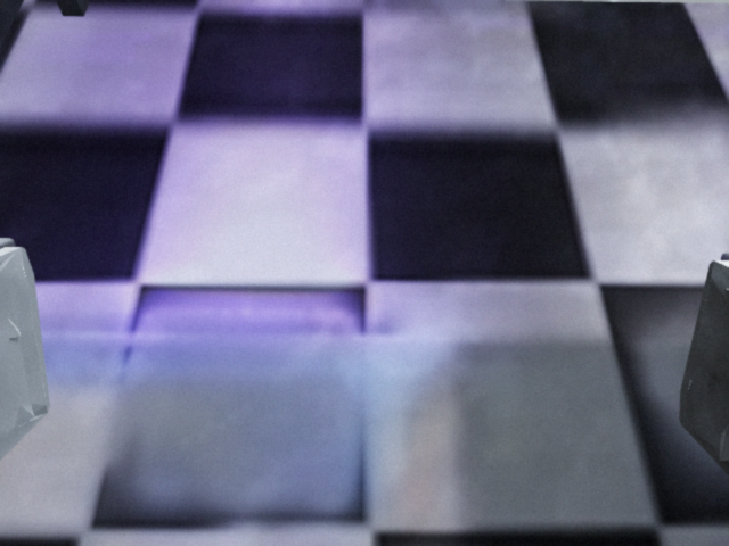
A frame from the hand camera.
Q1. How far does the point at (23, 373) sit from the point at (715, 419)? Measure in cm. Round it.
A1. 9 centimetres.

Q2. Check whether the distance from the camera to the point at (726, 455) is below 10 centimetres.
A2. Yes.

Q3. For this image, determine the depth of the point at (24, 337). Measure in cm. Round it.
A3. 8 centimetres.

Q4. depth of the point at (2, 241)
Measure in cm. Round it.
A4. 8 centimetres.

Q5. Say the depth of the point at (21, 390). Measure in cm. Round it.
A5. 7 centimetres.

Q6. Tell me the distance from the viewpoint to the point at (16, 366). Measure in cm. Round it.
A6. 7 centimetres.

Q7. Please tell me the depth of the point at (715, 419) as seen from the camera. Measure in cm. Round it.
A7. 7 centimetres.

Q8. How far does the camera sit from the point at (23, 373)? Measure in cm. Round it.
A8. 8 centimetres.

